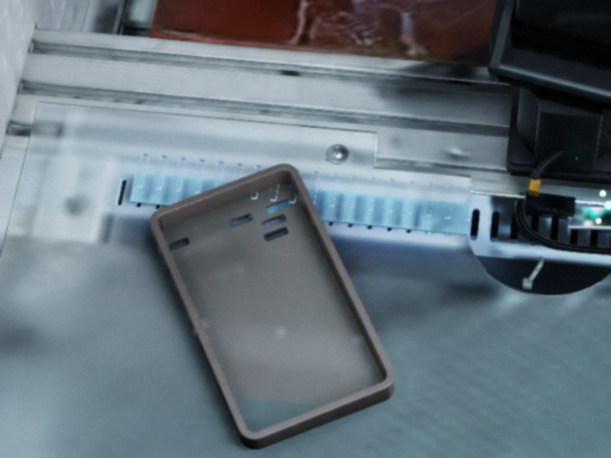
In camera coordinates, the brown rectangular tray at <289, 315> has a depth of 108 cm.
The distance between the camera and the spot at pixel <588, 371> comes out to 106 cm.
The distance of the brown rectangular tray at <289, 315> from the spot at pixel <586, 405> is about 17 cm.
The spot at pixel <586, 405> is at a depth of 105 cm.
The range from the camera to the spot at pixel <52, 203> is 113 cm.
